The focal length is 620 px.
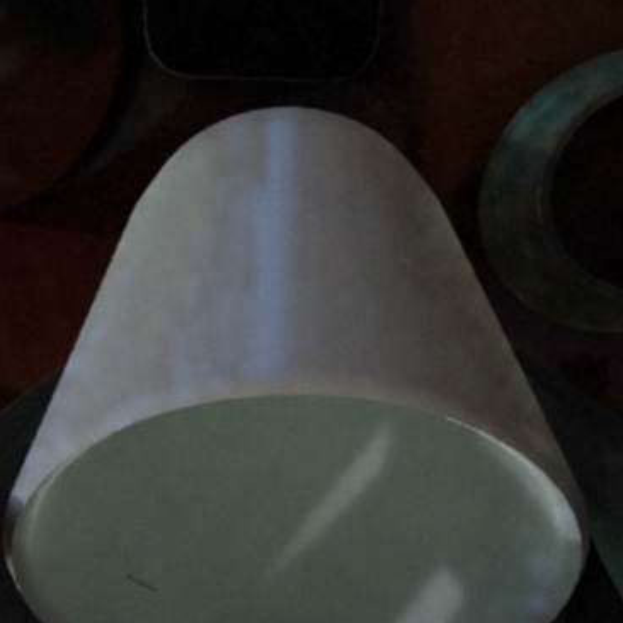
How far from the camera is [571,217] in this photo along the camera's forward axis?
0.813ft

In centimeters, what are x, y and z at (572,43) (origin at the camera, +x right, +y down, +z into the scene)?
(9.7, -10.0, 22.9)

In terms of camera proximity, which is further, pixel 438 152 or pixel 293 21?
pixel 438 152

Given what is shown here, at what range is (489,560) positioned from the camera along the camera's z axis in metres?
0.106

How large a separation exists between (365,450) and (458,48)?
16.5 centimetres

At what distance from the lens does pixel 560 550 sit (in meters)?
0.085

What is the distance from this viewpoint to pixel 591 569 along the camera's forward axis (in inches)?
3.91

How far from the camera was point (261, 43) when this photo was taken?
0.216 metres

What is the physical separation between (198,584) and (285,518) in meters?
0.023

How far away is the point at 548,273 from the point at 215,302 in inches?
6.33

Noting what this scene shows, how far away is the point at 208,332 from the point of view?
0.069 m

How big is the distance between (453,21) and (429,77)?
2.2 cm

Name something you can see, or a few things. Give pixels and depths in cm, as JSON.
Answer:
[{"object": "white mug", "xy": [283, 339], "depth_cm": 6.7}, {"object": "green teapot", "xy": [588, 213], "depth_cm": 24.6}]

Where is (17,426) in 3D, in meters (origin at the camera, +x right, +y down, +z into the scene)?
(-0.042, 0.016, 0.087)

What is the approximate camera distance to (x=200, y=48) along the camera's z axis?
219mm

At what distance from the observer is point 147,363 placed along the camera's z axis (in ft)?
0.224

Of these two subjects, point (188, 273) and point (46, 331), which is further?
point (46, 331)

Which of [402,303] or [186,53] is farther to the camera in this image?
[186,53]
